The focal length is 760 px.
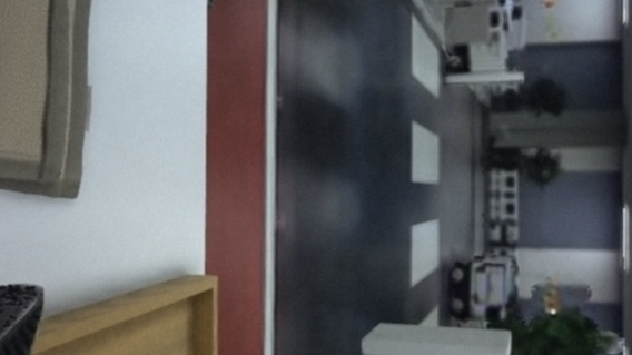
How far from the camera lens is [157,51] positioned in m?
0.538

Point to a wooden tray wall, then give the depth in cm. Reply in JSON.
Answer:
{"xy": [183, 287], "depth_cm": 52.5}

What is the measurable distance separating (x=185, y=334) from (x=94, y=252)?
13.1 centimetres

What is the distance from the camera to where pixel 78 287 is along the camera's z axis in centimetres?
44.8

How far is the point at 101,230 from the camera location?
0.472 meters

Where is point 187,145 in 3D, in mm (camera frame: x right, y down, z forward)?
(-99, -25, 586)

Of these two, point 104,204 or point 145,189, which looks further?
point 145,189

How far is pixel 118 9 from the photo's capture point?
488mm

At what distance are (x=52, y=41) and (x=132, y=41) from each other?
10.7 cm

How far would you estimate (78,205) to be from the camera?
44.8cm

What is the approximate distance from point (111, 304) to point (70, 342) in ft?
0.127

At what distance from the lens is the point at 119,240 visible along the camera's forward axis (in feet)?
1.614

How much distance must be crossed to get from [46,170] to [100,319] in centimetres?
9.1

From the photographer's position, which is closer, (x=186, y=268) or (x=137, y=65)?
(x=137, y=65)

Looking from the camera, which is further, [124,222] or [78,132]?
[124,222]

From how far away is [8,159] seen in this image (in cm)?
37.4

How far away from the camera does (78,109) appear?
17.19 inches

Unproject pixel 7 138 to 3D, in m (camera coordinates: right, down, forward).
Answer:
(-0.153, -0.019, 0.373)
